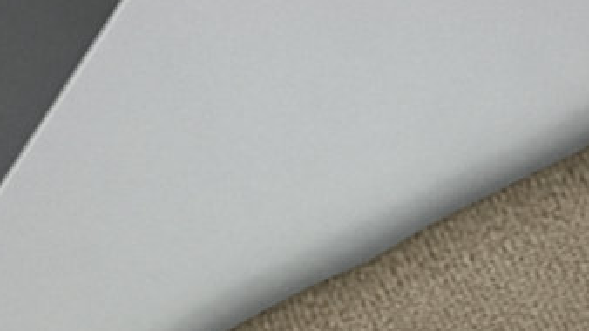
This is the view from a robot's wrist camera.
Prompt: what depth is the surface at column 117, row 164 at
Answer in centimeters. A rough figure will do.
Response: Approximately 36 centimetres.

Prompt: what depth is the surface at column 128, row 65 at
Answer in centimeters. A rough figure will do.
Response: Approximately 35 centimetres.

Prompt: what depth is the surface at column 558, row 183 at
Answer in centimeters. A rough figure will do.
Response: Approximately 34 centimetres.

Prompt: So how far away from us is the surface at column 500, row 283 in this picture? Answer in centimeters. A rough figure will do.
Response: Approximately 35 centimetres.

Prompt: Estimate how far the surface at column 117, row 164 lies from the surface at column 128, row 65 in the physical scene. Answer in centimeters. A rough figure will do.
Response: Approximately 3 centimetres.

